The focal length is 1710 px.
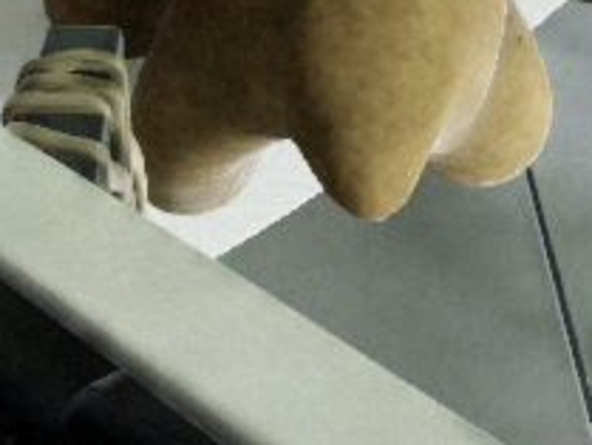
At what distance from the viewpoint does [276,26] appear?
0.795 feet

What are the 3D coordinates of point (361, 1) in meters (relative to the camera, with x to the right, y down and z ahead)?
(0.009, -0.031, 0.241)

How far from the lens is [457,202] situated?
1.17 meters

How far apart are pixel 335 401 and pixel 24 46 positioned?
0.27m

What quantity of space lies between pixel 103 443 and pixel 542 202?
3.648 feet

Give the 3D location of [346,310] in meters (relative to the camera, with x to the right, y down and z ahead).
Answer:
(0.030, 0.053, 1.026)

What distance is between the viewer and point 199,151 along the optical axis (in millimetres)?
276

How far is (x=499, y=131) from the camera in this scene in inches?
11.22

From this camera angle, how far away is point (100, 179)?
5.30 inches

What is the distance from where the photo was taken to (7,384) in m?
0.10

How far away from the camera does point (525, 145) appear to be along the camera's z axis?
0.29 m

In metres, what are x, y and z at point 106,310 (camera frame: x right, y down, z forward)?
(-0.011, 0.005, 0.097)

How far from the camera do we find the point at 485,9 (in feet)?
0.84

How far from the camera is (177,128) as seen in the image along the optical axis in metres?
0.27

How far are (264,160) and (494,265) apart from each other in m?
0.76
